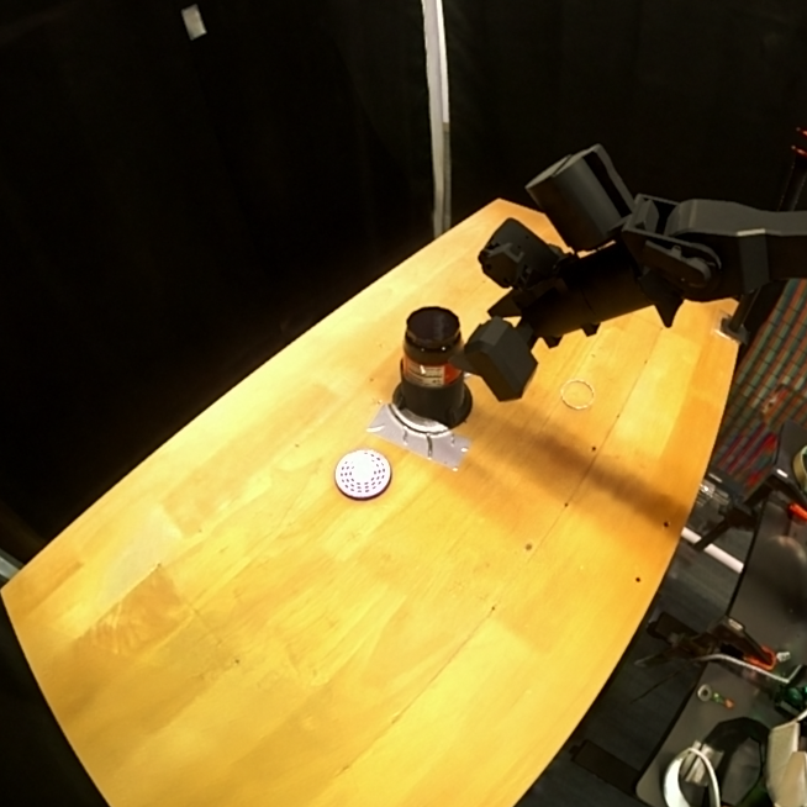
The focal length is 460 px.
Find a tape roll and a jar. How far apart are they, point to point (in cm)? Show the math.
Tape roll: at (798, 465), depth: about 43.5 cm
Jar: at (420, 349), depth: about 48.4 cm
Difference across the image: about 58.6 cm
Depth difference = 48.4 - 43.5 = 4.9 cm
Straight-line distance = sqrt(difference across the image^2 + depth difference^2) = sqrt(58.6^2 + 4.9^2) = 58.8 cm
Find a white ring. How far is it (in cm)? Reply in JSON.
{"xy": [669, 791], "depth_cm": 25.2}
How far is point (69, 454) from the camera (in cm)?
75.7
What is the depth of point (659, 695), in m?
0.906
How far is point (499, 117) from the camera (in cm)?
84.8
